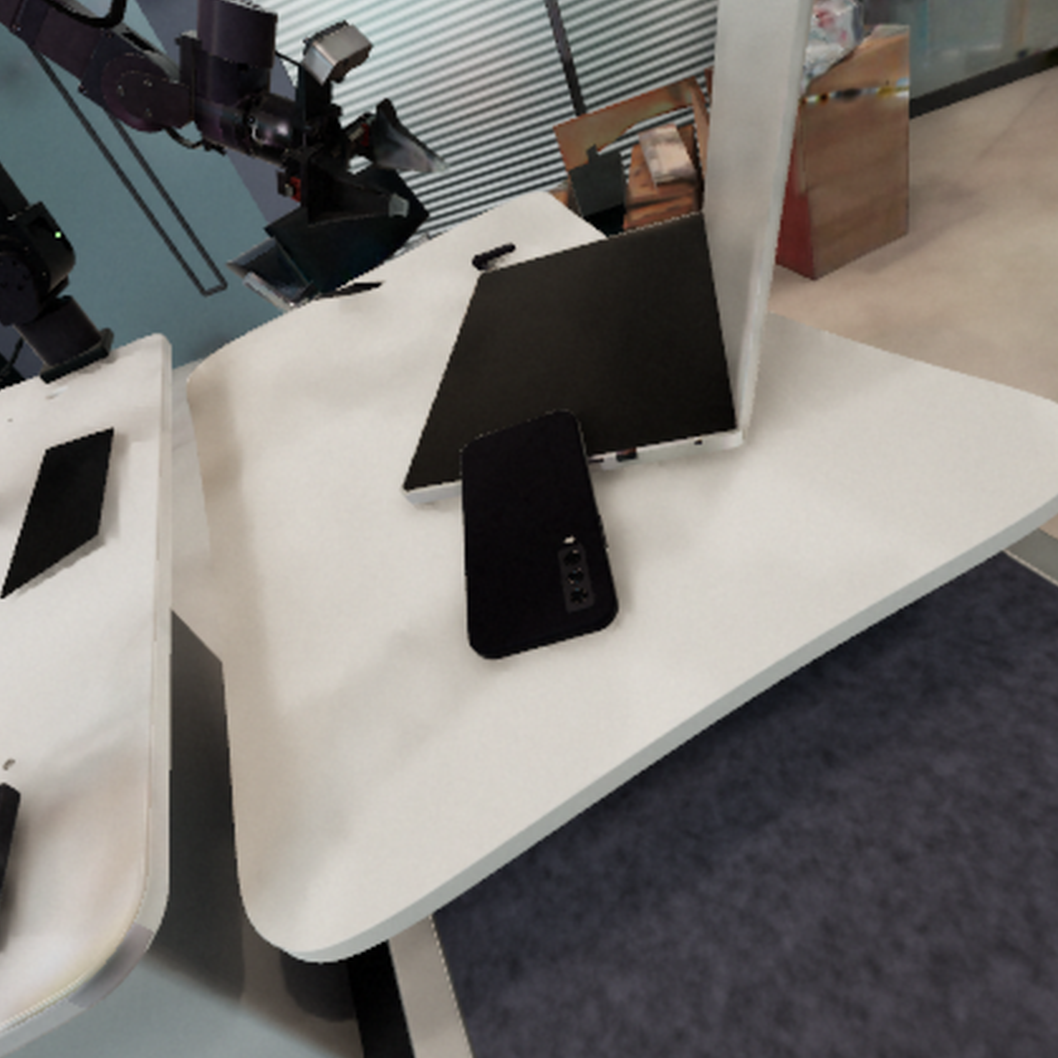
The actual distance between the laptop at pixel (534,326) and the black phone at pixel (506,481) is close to 204 millimetres.
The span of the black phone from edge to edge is 80 millimetres.
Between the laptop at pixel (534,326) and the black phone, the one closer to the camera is the black phone.
